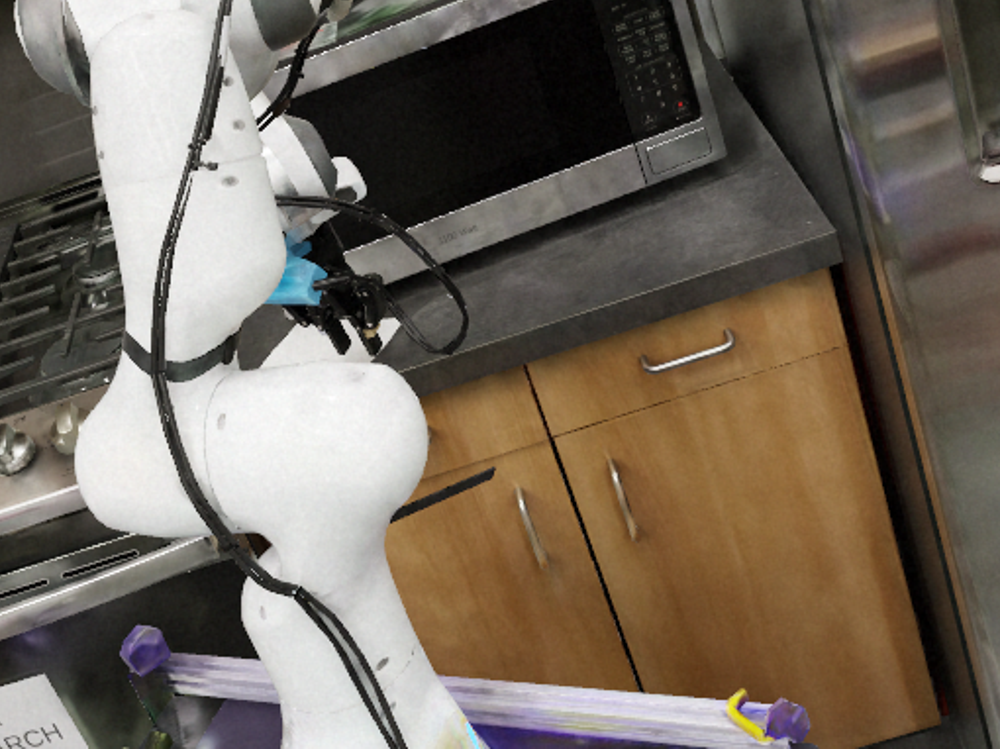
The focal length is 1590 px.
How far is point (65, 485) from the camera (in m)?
1.659
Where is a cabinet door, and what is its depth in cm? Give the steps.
Position in the image: (789, 548)
Endpoints: (619, 620), (893, 533)
Size in the image = √((893 − 619)² + (620 − 533)²) = 287 px
Physical size ≈ 33.7 cm
Depth = focal length × physical size / size in the image = 1590 × 33.7 / 287 = 186.7 cm
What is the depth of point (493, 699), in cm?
124.4
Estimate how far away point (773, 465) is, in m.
1.817
